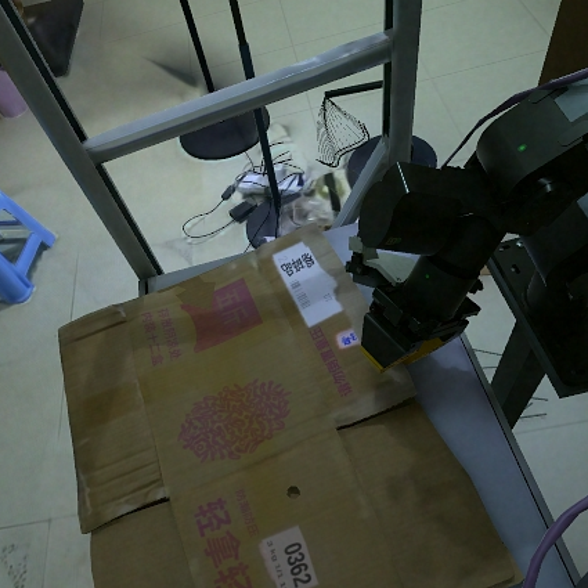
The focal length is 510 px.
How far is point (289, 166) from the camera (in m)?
1.99
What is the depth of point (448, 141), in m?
1.89
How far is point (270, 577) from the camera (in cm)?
50.3
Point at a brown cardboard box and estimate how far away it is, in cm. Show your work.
Location: (183, 433)
Opposite edges: (80, 529), (420, 404)
Apparent size = √((420 - 80)² + (529 - 404)²) = 362 px
Physical size ≈ 40.0 cm
Distance = focal length × physical size / apparent size = 510 × 40.0 / 362 = 56.4 cm
